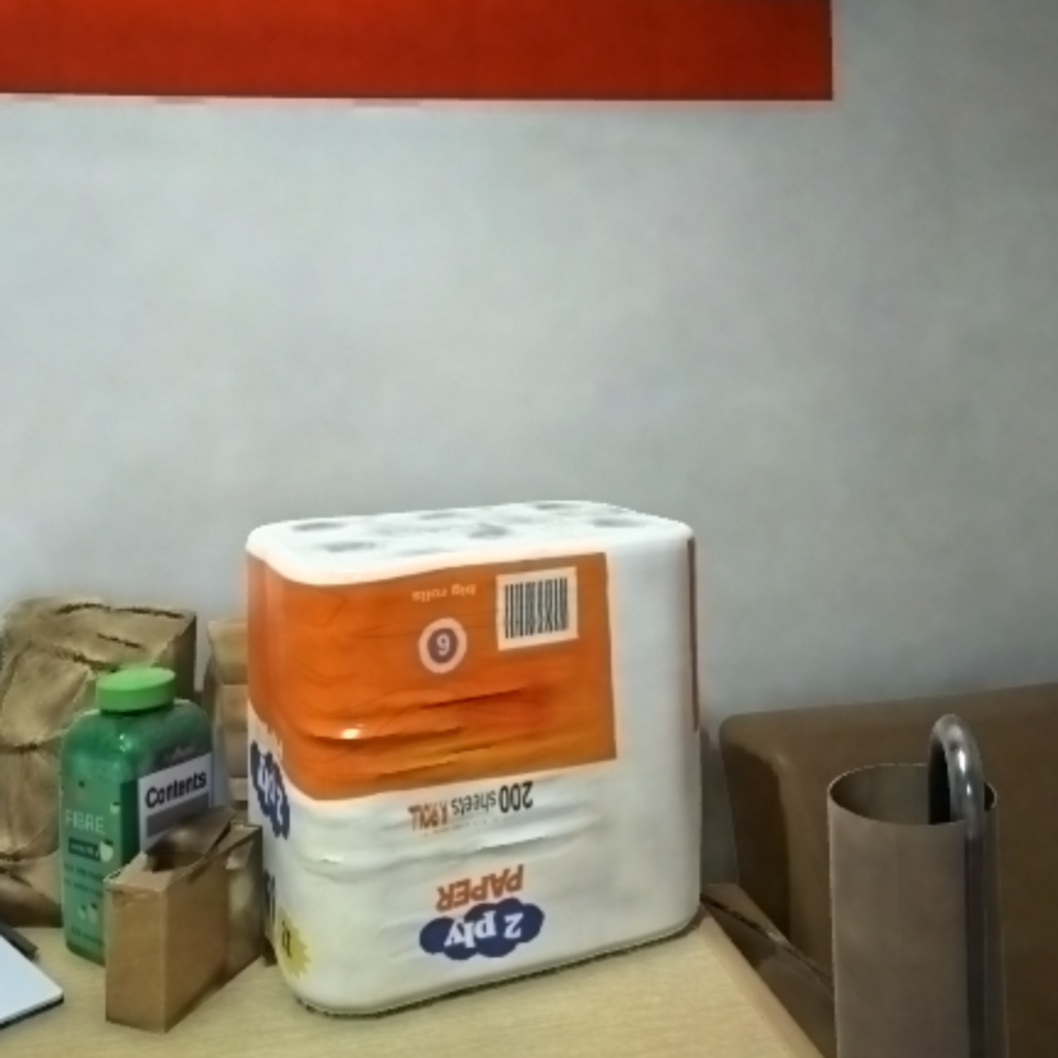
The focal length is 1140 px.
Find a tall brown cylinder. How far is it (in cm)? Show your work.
Location: (914, 992)
Endpoints: (832, 917), (964, 914)
Apparent size = √((964 − 832)² + (917 − 914)²) = 132 px
Physical size ≈ 3.6 cm
Depth = focal length × physical size ÷ apparent size = 1140 × 3.6 ÷ 132 = 31.1 cm
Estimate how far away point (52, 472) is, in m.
0.999
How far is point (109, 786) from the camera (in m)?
0.789
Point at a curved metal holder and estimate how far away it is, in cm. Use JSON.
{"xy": [961, 796], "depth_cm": 30.4}
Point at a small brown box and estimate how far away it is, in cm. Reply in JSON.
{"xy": [202, 943], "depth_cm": 75.3}
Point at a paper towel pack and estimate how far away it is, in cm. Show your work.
Location: (499, 838)
Endpoints: (469, 508), (478, 983)
Apparent size = √((478 − 469)² + (983 − 508)²) = 475 px
Physical size ≈ 33.2 cm
Depth = focal length × physical size ÷ apparent size = 1140 × 33.2 ÷ 475 = 79.7 cm
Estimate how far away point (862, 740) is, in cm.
106.0
